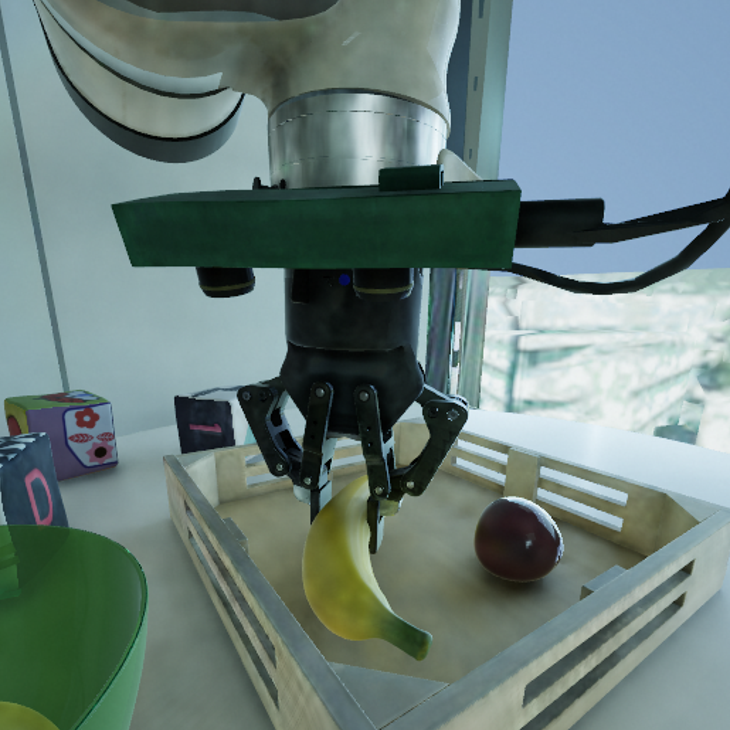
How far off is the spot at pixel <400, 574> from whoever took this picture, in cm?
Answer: 25.2 cm
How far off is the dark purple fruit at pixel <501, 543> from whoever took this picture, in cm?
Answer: 24.1 cm
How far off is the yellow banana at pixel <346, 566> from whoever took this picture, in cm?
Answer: 18.4 cm
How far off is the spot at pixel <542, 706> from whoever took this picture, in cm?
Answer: 13.4 cm
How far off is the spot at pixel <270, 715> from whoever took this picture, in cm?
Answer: 15.3 cm
